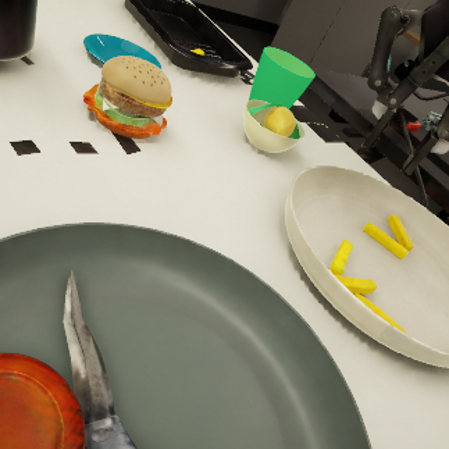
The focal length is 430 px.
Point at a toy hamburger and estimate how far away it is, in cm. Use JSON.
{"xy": [143, 95], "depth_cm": 40.0}
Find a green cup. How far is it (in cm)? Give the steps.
Position in the image: (275, 67)
Edge pixels: (256, 71), (305, 88)
Size in the image = √((305 - 256)² + (88 - 71)²) = 52 px
True size ≈ 6.9 cm
Depth = focal length · true size / size in the image = 430 · 6.9 / 52 = 57.1 cm
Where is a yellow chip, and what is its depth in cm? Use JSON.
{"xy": [345, 250], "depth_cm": 41.3}
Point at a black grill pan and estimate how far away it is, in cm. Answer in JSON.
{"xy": [167, 24], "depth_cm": 72.2}
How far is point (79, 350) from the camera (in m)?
0.233
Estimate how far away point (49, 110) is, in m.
0.405
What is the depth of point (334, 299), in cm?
34.6
